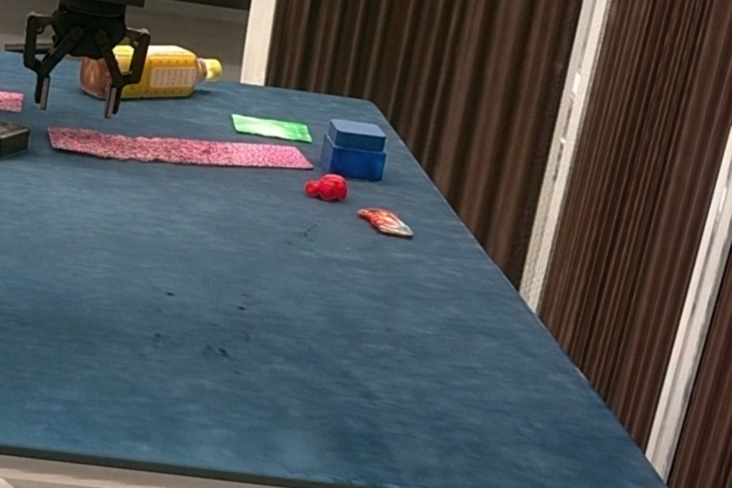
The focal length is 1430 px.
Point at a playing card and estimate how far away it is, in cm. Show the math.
Location: (81, 136)
Endpoints: (50, 136), (100, 141)
Size in the image = sqrt((100 - 50)**2 + (141 - 136)**2) = 50 px
True size ~ 5.6 cm
Distance = focal length * true size / size in the image = 1430 * 5.6 / 50 = 160.2 cm
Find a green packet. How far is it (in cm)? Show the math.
Location: (264, 126)
Endpoints: (233, 122), (307, 133)
Size in the image = sqrt((307 - 233)**2 + (133 - 122)**2) = 75 px
True size ~ 9.4 cm
Distance = focal length * true size / size in the image = 1430 * 9.4 / 75 = 179.2 cm
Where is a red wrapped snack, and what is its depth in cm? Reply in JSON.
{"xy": [389, 218], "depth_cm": 147.1}
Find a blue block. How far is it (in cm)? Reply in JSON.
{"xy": [358, 142], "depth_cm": 162.9}
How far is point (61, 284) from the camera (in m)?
1.173
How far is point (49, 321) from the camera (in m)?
1.094
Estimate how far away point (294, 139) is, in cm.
177.4
